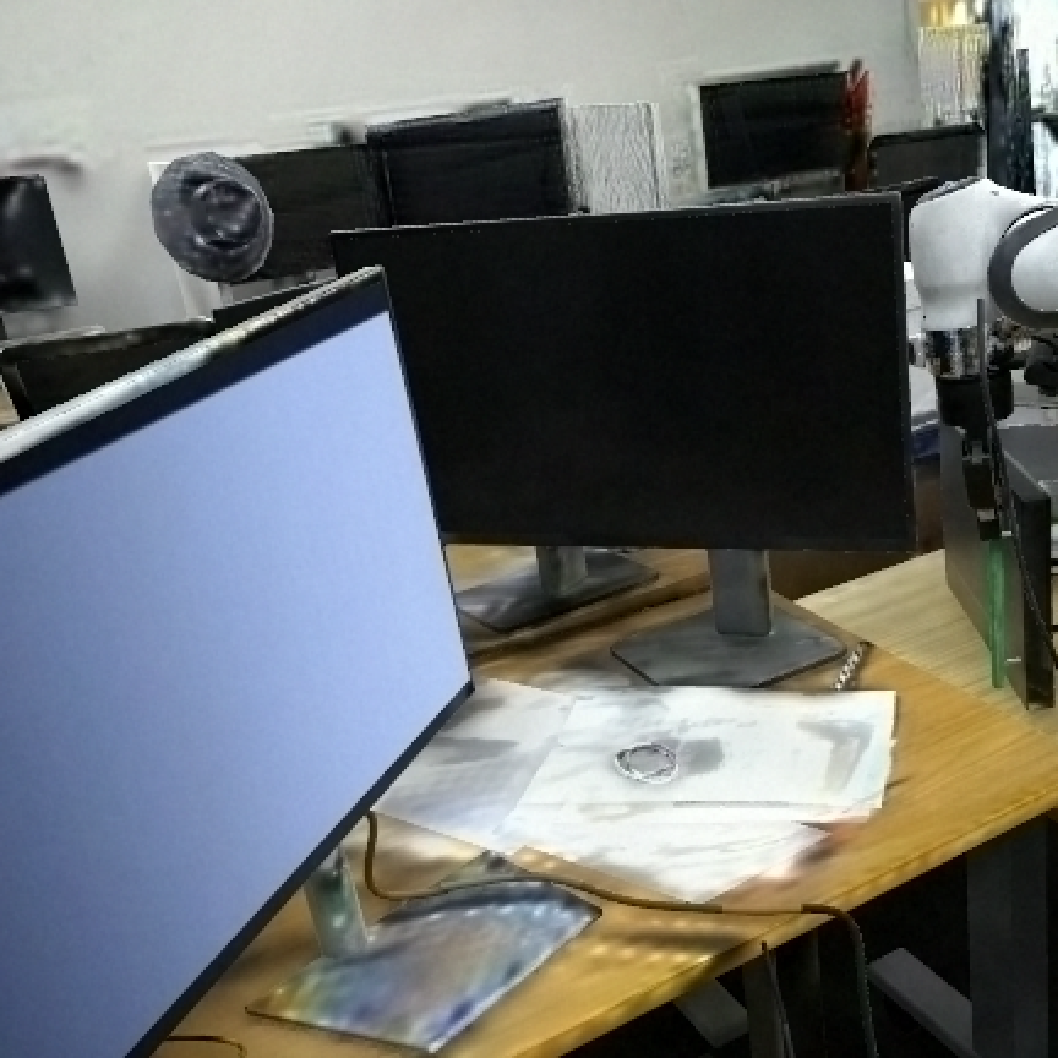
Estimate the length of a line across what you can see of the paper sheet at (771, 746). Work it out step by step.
Physical size ≈ 32.9 cm
Endpoints: (561, 743), (888, 748)
Apparent size = √((888 - 561)² + (748 - 743)²) = 327 px
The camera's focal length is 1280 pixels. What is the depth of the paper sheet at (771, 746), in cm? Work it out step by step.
Depth = focal length · physical size / apparent size = 1280 · 32.9 / 327 = 128.8 cm
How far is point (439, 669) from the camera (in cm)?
110.2
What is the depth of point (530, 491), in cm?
139.3
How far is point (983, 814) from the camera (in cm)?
111.3
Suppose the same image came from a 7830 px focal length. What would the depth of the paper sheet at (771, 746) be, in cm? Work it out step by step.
Depth = focal length · physical size / apparent size = 7830 · 32.9 / 327 = 787.8 cm
